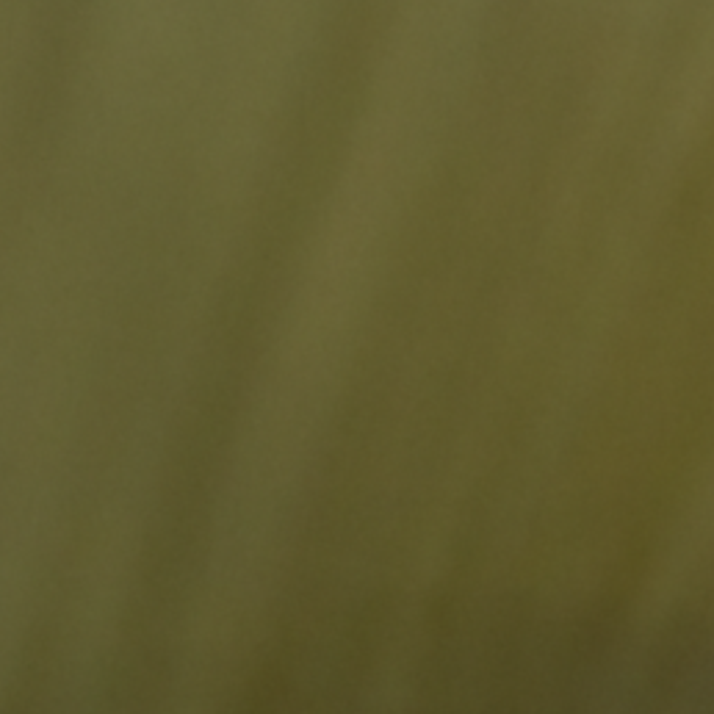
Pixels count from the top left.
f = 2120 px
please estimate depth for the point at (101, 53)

I'd estimate 4.5 inches.

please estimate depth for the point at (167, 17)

I'd estimate 4.5 inches.

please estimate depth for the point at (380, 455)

I'd estimate 4.8 inches.

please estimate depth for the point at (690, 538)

I'd estimate 4.8 inches.

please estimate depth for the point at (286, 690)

I'd estimate 4.9 inches.

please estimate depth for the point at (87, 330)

I'd estimate 4.7 inches.

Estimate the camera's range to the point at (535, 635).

That's 4.9 inches.

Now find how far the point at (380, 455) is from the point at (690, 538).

Best guess: 0.7 inches.

